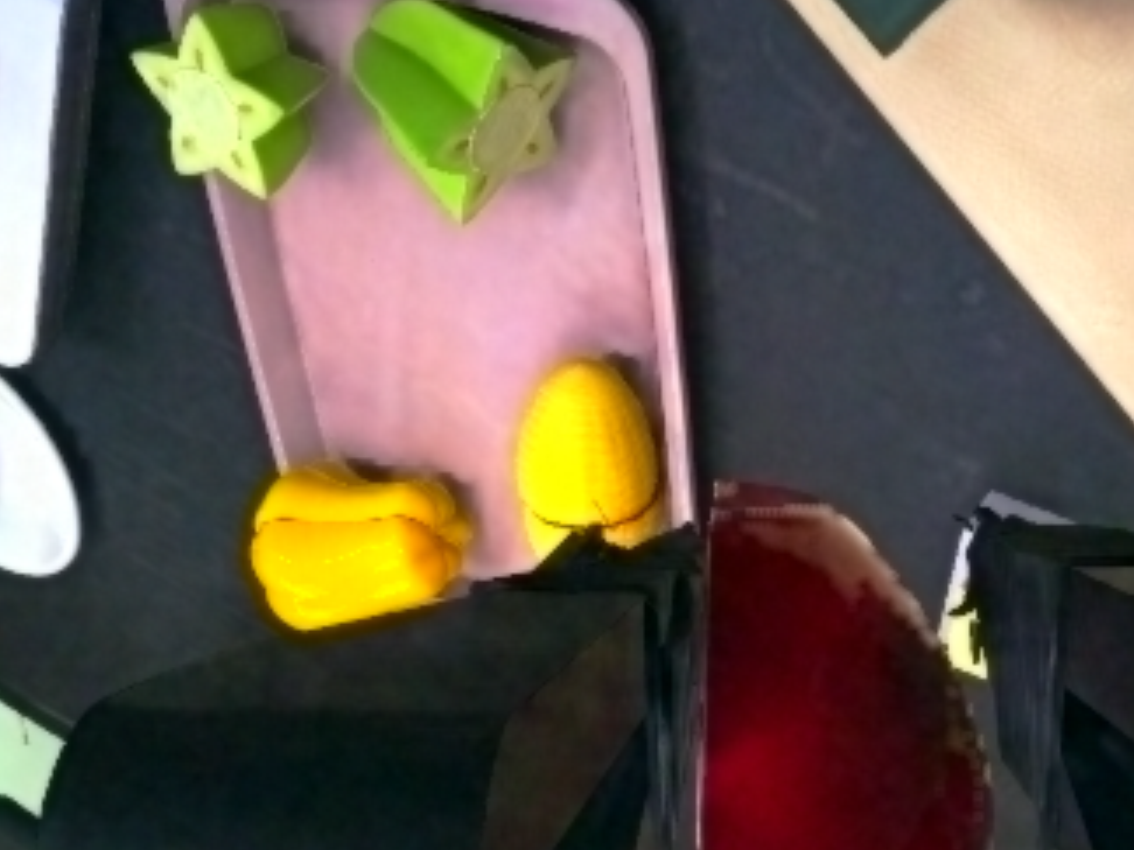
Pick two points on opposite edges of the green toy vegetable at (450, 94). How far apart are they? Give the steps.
True span ≈ 4.3 cm
Edge pixels: (391, 139), (529, 35)
Apparent span = sqrt((529 - 391)^2 + (139 - 35)^2) = 173 px
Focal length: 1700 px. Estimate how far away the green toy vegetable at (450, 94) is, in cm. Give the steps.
Depth = focal length * true span / apparent span = 1700 * 4.3 / 173 = 42.3 cm
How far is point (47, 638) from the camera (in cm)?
68.1
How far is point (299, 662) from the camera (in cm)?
8.8
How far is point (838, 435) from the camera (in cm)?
43.9
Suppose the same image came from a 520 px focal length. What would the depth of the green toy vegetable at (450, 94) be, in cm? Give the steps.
Depth = focal length * true span / apparent span = 520 * 4.3 / 173 = 12.9 cm
